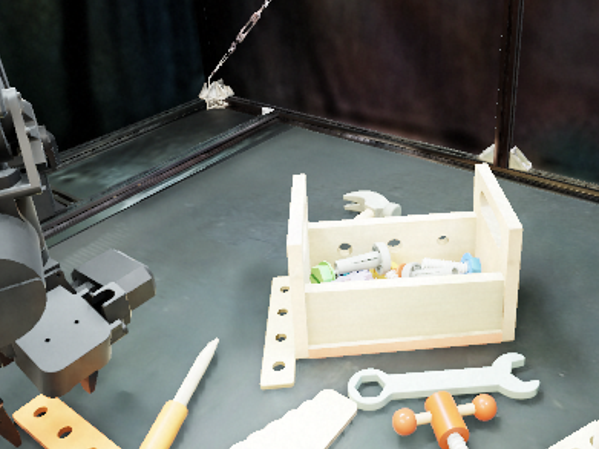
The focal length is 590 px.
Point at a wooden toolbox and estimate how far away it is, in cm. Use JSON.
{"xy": [327, 327], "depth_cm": 53.8}
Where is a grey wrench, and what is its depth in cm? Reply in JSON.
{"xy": [420, 380], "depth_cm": 50.7}
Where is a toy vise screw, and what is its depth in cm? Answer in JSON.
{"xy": [446, 428], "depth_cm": 44.7}
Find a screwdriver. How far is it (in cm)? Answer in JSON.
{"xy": [178, 411], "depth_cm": 47.5}
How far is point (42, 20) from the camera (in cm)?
87.5
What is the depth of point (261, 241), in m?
0.723
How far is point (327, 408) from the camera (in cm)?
48.8
